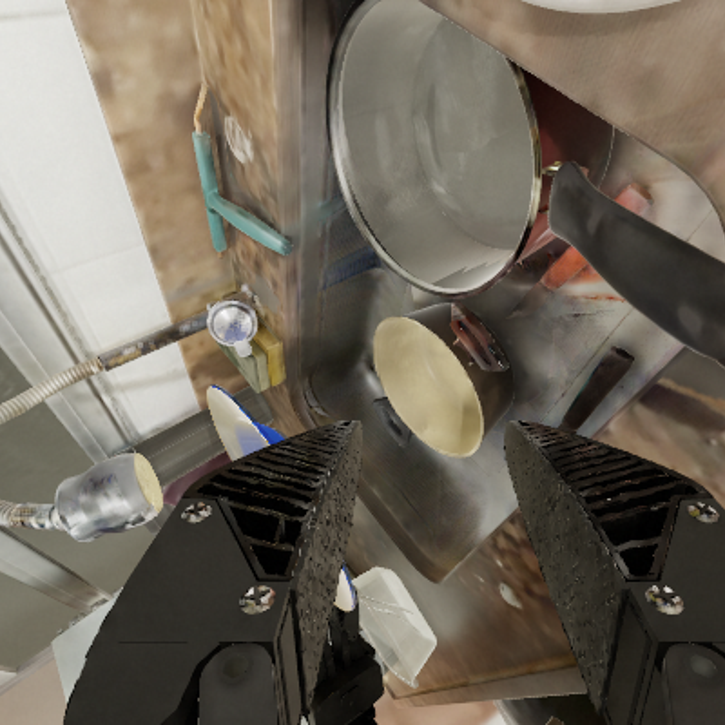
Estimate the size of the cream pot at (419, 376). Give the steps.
Real span ≈ 16.9 cm
Opposite edges: (441, 452), (445, 302)
Apparent span = √((445 - 441)² + (452 - 302)²) = 150 px
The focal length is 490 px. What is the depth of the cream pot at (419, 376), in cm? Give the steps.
Distance = focal length × real span / apparent span = 490 × 16.9 / 150 = 55.2 cm
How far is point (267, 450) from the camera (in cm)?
11.1
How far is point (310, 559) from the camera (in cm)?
7.7
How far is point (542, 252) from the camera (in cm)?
40.0
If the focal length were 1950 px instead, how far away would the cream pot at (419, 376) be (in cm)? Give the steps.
Distance = focal length × real span / apparent span = 1950 × 16.9 / 150 = 219.7 cm
